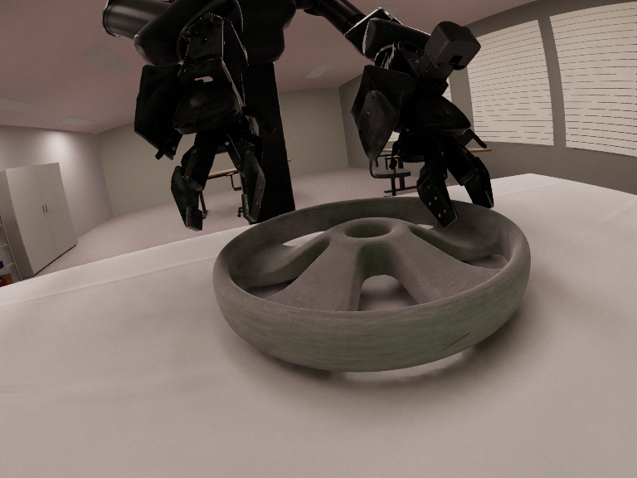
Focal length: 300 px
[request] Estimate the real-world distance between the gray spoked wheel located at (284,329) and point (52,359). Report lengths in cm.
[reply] 24.2
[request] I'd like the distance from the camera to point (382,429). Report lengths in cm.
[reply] 12.2
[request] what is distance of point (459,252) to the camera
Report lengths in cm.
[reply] 27.1
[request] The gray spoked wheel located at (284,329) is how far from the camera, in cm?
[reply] 15.5
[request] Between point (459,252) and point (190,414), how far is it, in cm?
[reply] 26.7
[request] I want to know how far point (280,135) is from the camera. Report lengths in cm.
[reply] 87.7
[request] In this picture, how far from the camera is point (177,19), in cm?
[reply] 26.9
